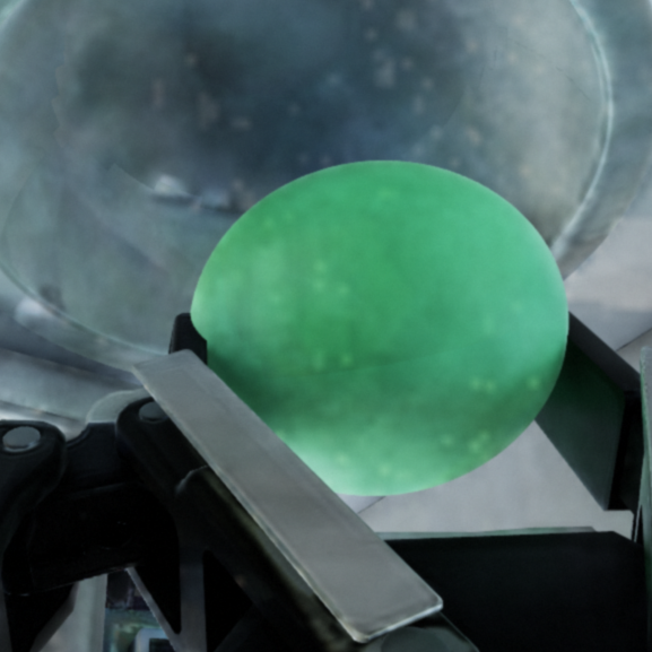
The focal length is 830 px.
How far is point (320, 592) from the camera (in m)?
0.073
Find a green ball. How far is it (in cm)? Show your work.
Location: (459, 351)
Opposite edges: (269, 194), (515, 440)
Apparent size = √((515 − 269)² + (440 − 194)²) = 348 px
Actual size ≈ 6.0 cm
Distance = focal length × actual size / apparent size = 830 × 6.0 / 348 = 14.3 cm
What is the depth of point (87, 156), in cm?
23.4
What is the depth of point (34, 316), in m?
0.221
